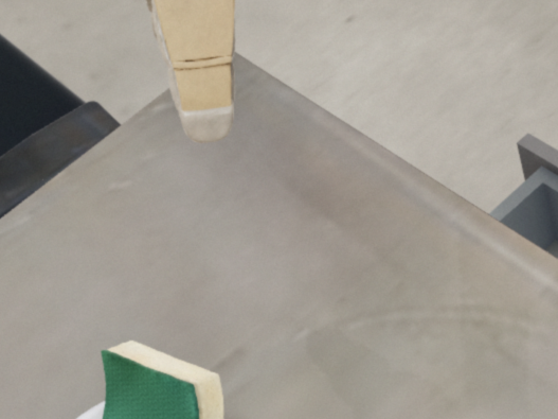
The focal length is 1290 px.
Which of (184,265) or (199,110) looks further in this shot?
(184,265)

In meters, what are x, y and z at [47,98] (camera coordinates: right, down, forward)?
(-0.314, -0.151, 1.769)

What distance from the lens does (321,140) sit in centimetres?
100.7

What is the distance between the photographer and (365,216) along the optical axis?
94.2 cm

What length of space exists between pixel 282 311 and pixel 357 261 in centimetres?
6.4

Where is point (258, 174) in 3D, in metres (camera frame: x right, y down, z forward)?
(-0.016, -0.027, 1.003)

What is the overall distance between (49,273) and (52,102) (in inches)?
31.27

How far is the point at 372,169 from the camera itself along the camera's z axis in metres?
0.971

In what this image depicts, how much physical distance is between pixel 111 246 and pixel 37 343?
94 mm

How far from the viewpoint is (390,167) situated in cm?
96.7

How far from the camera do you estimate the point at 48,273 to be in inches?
39.41

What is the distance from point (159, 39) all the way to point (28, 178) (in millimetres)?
631

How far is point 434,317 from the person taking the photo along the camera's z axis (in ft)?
2.837

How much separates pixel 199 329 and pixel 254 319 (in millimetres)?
41

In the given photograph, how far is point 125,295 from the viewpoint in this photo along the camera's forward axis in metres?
0.962

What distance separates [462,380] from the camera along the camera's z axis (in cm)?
82.6

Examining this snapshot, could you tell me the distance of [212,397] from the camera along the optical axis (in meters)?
0.760

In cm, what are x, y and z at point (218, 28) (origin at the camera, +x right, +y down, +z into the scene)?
(-3.4, -10.2, 72.9)

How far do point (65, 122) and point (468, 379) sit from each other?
2.264 ft
